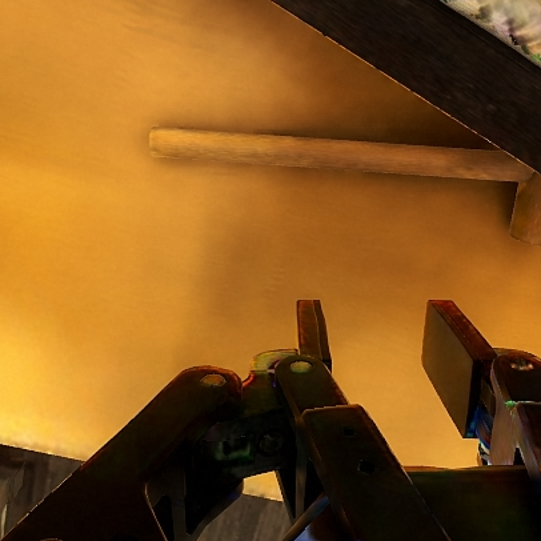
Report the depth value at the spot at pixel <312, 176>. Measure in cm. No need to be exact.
24 centimeters from the camera.
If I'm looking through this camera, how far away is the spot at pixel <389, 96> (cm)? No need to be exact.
23 centimeters from the camera.
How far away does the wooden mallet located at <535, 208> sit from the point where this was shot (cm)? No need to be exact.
The camera is 23 centimeters from the wooden mallet located at <535, 208>.
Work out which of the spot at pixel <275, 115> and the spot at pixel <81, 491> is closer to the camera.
Should be the spot at pixel <81, 491>.
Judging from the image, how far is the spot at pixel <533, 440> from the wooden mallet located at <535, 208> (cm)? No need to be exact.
About 16 centimeters apart.
